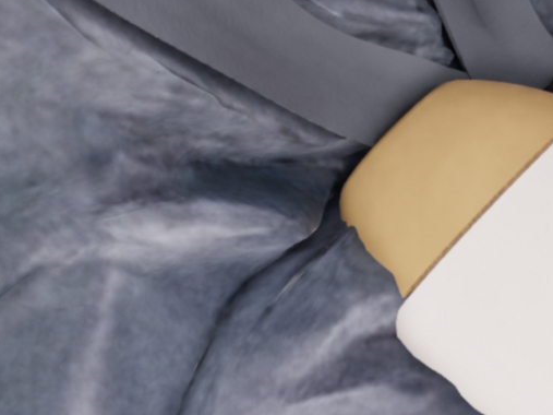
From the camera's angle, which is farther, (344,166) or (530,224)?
(344,166)

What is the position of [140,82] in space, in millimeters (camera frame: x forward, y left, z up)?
(122, 21, 19)

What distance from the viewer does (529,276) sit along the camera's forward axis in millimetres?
128

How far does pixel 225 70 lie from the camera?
126 millimetres

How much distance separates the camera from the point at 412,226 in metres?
0.136

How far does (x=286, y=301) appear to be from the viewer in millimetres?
141

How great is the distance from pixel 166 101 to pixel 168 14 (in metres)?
0.014

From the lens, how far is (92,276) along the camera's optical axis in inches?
5.31

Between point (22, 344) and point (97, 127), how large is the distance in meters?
0.037

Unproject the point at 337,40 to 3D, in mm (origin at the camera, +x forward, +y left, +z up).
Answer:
(147, -12, 31)

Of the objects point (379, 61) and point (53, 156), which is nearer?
point (53, 156)

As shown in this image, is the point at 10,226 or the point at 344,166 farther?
the point at 344,166

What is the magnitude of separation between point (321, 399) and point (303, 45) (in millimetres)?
62

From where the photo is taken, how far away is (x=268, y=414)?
0.134 meters

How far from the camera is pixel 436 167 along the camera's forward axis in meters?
0.138

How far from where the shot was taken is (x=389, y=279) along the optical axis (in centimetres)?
13.6

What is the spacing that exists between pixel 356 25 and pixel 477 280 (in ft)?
0.184

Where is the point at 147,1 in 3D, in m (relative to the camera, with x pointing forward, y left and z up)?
(0.115, 0.019, 0.030)

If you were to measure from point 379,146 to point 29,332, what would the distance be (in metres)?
0.068

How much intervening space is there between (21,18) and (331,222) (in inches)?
2.72

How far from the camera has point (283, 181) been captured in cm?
15.3
